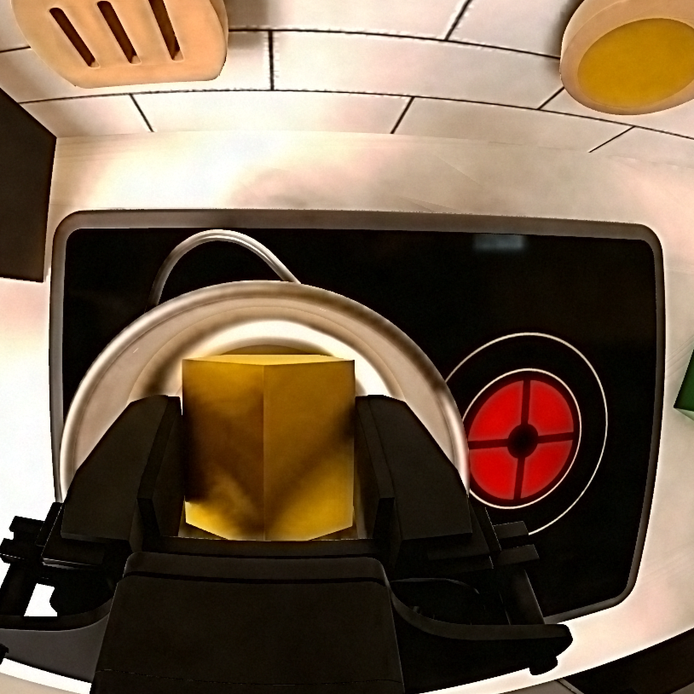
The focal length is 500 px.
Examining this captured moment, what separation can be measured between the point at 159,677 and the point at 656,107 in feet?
0.469

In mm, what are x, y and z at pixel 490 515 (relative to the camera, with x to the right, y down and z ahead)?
(63, 73, 203)

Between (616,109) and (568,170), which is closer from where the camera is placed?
(616,109)

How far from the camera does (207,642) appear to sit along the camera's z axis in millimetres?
40

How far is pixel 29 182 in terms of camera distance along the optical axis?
6.10 inches

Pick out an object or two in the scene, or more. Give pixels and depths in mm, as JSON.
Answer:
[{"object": "yellow block", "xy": [265, 437], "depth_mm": 98}, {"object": "wooden spoon", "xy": [661, 56], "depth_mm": 83}, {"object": "wooden slotted spatula", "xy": [80, 5], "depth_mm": 63}]

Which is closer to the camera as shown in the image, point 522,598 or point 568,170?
point 522,598

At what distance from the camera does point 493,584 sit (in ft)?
0.281

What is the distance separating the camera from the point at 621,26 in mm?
77

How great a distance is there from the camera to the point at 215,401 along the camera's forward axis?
105 mm

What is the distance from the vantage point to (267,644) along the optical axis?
40 millimetres

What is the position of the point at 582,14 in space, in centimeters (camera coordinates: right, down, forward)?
(5.3, -6.7, 8.2)

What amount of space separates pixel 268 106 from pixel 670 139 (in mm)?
177

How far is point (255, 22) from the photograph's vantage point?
108 mm

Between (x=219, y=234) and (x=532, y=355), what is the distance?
0.136m

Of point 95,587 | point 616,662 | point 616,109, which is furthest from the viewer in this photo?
point 616,662

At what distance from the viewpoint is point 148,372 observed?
176mm

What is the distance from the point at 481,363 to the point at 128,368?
0.133m
